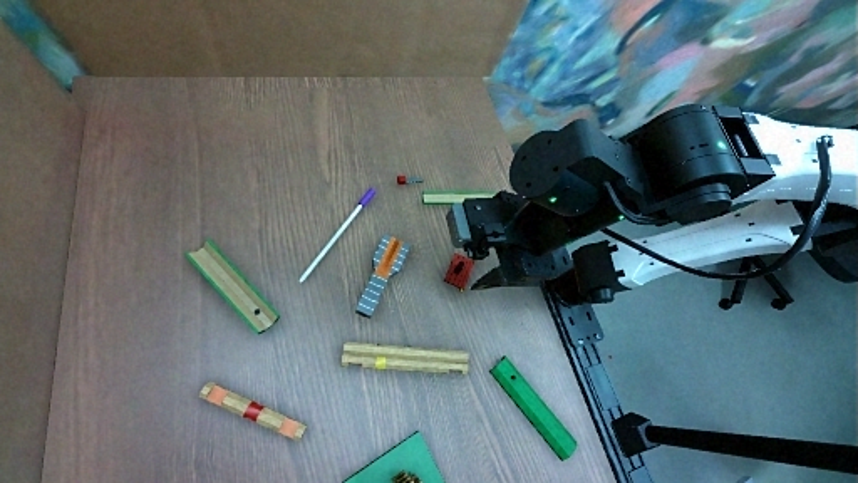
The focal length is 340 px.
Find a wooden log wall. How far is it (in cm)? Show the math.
Pixel: (411, 356)
Opposite edges: (342, 354), (467, 362)
Size in pixels = √((467 - 342)² + (362 - 354)²) = 125 px
Real size ≈ 19.5 cm
Distance from the camera = focal length × real size / size in pixels = 340 × 19.5 / 125 = 53.0 cm
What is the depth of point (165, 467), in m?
0.424
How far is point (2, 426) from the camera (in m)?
0.360
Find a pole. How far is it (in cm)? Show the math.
Pixel: (369, 193)
Opposite edges: (300, 281), (373, 189)
Size in pixels = √((373 - 300)² + (281 - 189)²) = 117 px
Real size ≈ 20.9 cm
Distance from the camera = focal length × real size / size in pixels = 340 × 20.9 / 117 = 60.7 cm
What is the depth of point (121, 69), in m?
0.611
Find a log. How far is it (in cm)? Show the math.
Pixel: (285, 430)
Opposite edges: (202, 388), (302, 433)
Size in pixels = √((302 - 202)² + (433 - 388)²) = 110 px
Real size ≈ 14.4 cm
Distance from the camera = focal length × real size / size in pixels = 340 × 14.4 / 110 = 44.5 cm
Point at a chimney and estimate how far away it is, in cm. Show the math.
Pixel: (391, 254)
Opposite edges: (363, 316), (396, 241)
Size in pixels = √((396 - 363)² + (316 - 241)²) = 82 px
Real size ≈ 14.2 cm
Distance from the camera = focal length × real size / size in pixels = 340 × 14.2 / 82 = 58.9 cm
